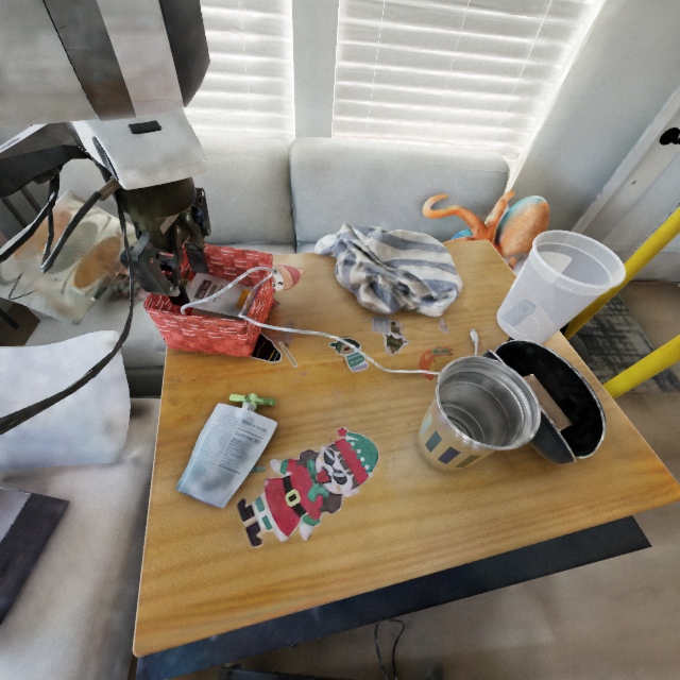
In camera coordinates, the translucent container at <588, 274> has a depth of 47.2 cm.
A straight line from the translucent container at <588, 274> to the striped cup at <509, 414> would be 28.5 cm long.
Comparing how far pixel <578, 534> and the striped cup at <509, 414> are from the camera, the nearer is the striped cup at <509, 414>.
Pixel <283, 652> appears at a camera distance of 95.2 cm.
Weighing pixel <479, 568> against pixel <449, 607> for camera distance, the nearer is pixel <479, 568>.
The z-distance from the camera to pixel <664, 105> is 130.6 cm.
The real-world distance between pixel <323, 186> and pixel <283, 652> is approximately 156.3 cm.
